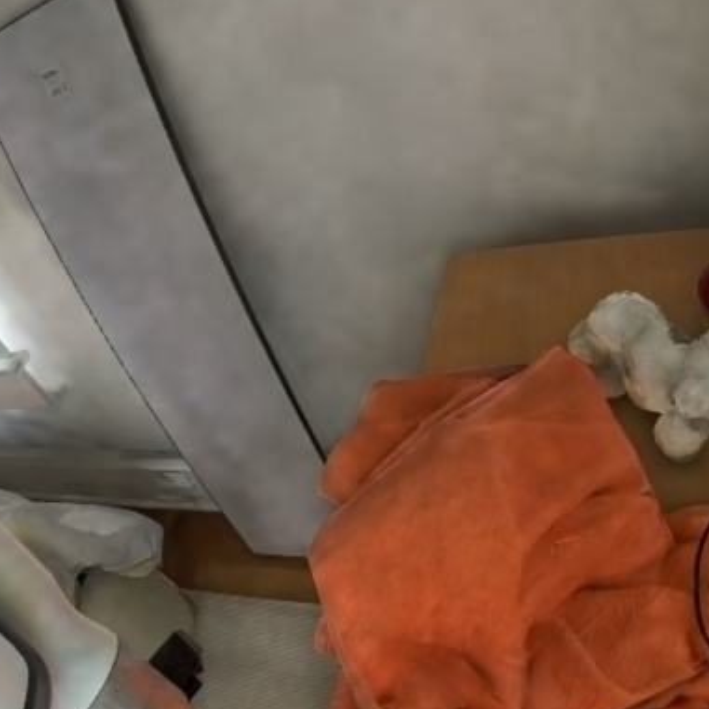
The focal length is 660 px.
### What is the true 3D distance from the orange towel at pixel [525, 646] to the long grey panel at pixel [60, 103], in cm? Roughly is fine. Digits only.
94

### Which of these is closer to the viewer: the orange towel at pixel [525, 646] or the long grey panel at pixel [60, 103]?
orange towel

### I'd like the distance from the camera to the point at [358, 36]. Give it in cm. Roughly is fine. Digits only.
74

### Between the point at [95, 341] and the point at [41, 34], what's closest to the camera?
point at [41, 34]

